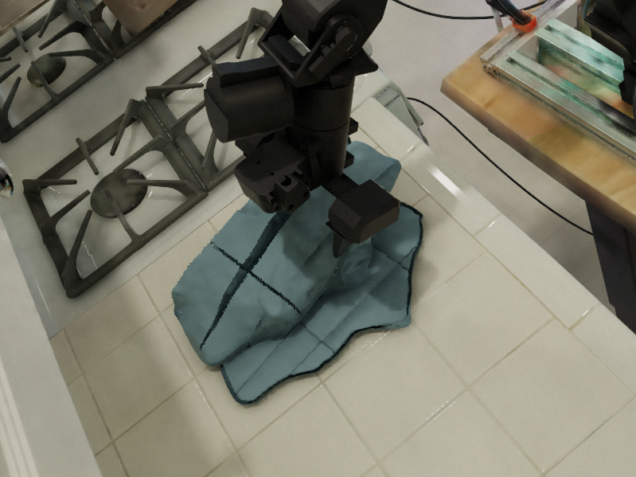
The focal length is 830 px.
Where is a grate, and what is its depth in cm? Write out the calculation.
Position in the image: (31, 187)
Opposite edges: (43, 243), (175, 144)
Span in pixels = √((175 − 43)² + (243 − 144)²) = 165 px
Real span ≈ 22.9 cm
Depth = focal length × real span ÷ span in pixels = 830 × 22.9 ÷ 165 = 115.2 cm
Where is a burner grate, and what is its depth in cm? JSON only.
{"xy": [116, 45], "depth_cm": 136.9}
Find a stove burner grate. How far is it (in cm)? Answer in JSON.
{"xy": [156, 99], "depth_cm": 125.7}
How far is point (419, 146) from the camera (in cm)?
101.3
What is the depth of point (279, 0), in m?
1.296
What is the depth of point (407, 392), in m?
0.824
